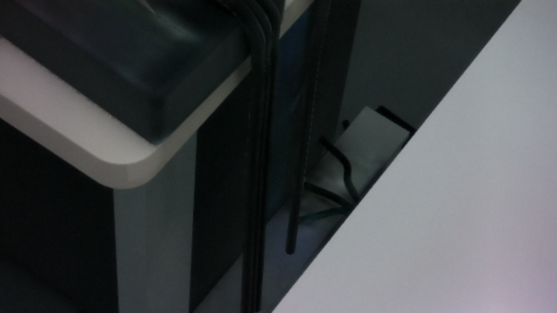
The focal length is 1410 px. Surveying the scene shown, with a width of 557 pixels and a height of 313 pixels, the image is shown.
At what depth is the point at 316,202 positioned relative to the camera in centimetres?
151.6

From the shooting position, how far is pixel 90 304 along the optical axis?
143.1 centimetres

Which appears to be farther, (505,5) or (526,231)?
(505,5)

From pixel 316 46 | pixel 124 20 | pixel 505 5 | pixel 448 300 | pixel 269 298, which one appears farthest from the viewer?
pixel 505 5

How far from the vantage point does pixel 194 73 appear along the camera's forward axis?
69.4cm

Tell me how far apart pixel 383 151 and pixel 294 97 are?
0.815ft

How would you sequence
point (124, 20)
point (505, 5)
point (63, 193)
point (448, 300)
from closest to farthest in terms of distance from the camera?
point (448, 300)
point (124, 20)
point (63, 193)
point (505, 5)

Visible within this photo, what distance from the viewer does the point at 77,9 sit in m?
0.701

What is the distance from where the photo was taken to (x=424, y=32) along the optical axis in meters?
1.692

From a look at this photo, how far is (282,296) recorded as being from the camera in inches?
57.82

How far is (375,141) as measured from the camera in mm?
1565

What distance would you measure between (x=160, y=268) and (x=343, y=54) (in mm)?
372

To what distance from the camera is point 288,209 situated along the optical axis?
4.950 feet

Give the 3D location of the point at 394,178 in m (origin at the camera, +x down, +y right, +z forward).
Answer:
(0.011, 0.055, 0.670)

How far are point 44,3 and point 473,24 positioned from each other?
106.6cm

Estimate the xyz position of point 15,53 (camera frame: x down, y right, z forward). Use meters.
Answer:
(-0.054, -0.138, 0.738)

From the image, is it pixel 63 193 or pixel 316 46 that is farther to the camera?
pixel 63 193

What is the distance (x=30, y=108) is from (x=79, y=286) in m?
0.714

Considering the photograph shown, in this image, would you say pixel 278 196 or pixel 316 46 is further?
pixel 278 196

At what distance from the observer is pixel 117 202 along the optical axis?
1037 mm

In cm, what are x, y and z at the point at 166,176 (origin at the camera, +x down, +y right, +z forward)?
(1.4, -8.1, 101.6)

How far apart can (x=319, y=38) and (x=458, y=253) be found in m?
0.212

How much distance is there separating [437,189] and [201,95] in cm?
13.3
